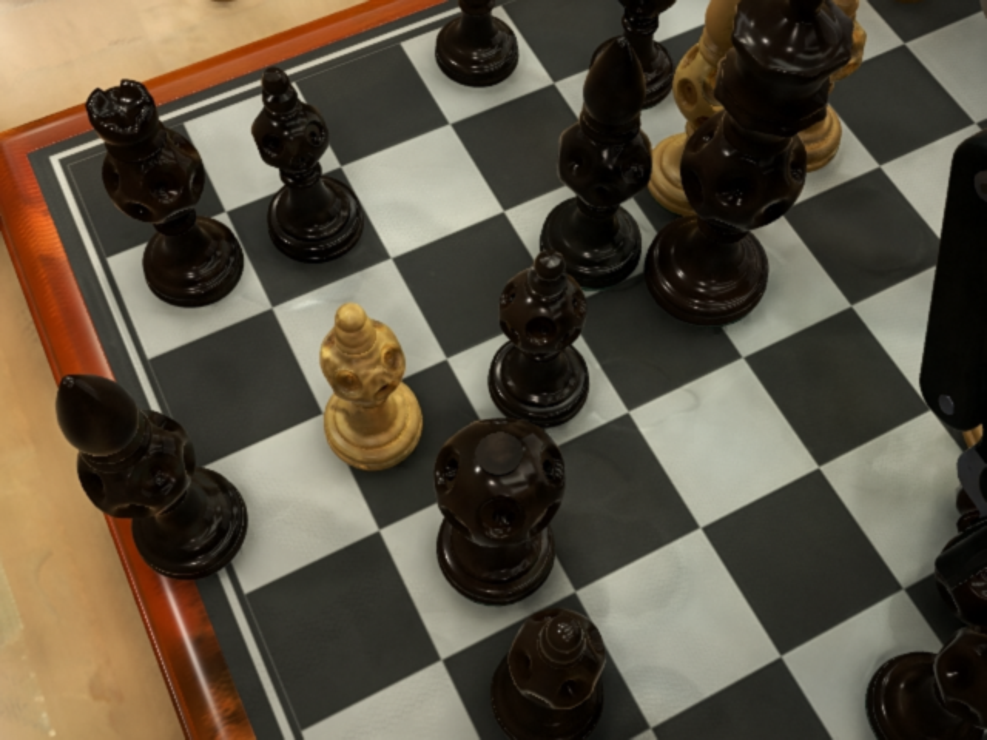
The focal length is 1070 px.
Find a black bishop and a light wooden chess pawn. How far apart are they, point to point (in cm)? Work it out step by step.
Black bishop: at (603, 232), depth ≈ 31.9 cm
Light wooden chess pawn: at (369, 417), depth ≈ 29.0 cm
Gap across the image ≈ 8.6 cm
Depth gap = 31.9 − 29.0 = 2.9 cm
Distance = √(gap across the image² + depth gap²) = √(8.6² + 2.9²) = 9.1 cm
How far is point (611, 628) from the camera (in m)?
0.283
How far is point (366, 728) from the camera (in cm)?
27.1
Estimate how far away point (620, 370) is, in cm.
31.8
